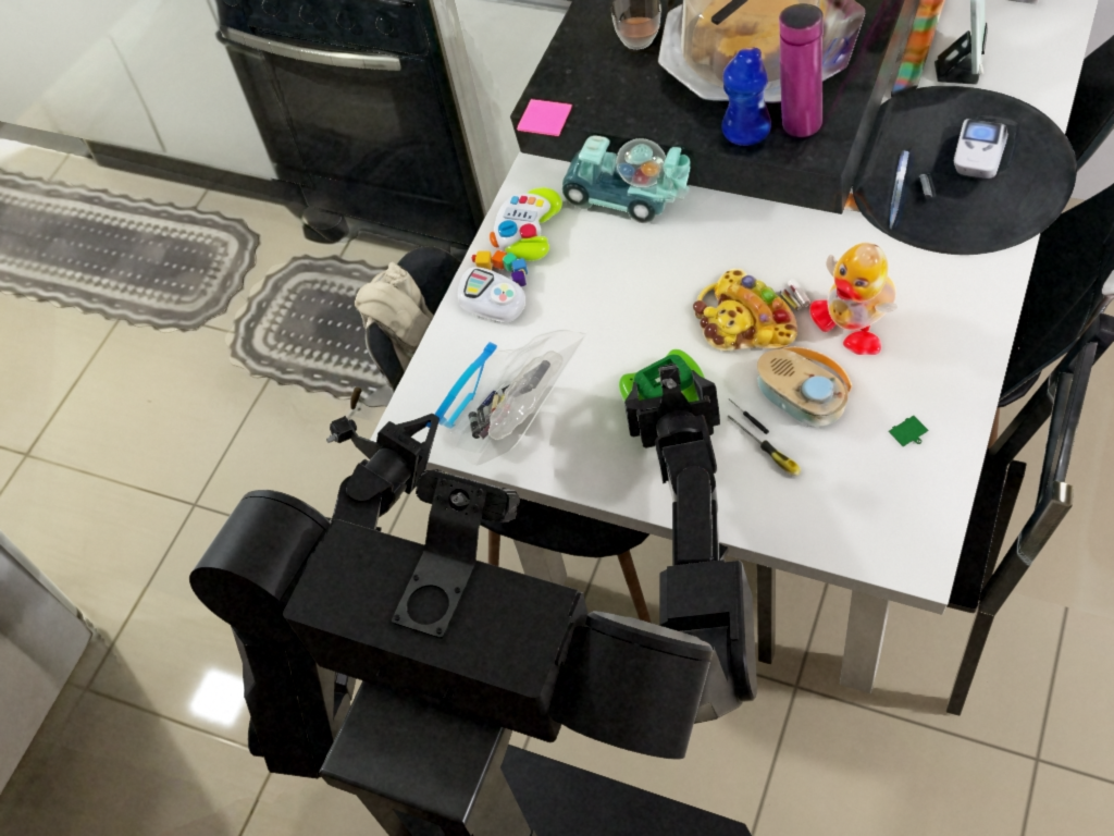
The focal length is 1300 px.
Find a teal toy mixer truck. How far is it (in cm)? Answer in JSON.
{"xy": [644, 188], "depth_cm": 209.9}
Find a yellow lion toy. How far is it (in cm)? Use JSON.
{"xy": [757, 304], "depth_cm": 196.8}
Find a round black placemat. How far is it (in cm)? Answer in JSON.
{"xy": [952, 207], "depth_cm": 205.9}
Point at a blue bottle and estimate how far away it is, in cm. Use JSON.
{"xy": [749, 121], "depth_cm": 203.3}
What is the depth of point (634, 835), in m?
2.130
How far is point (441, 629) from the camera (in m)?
1.181
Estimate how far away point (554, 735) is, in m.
1.227
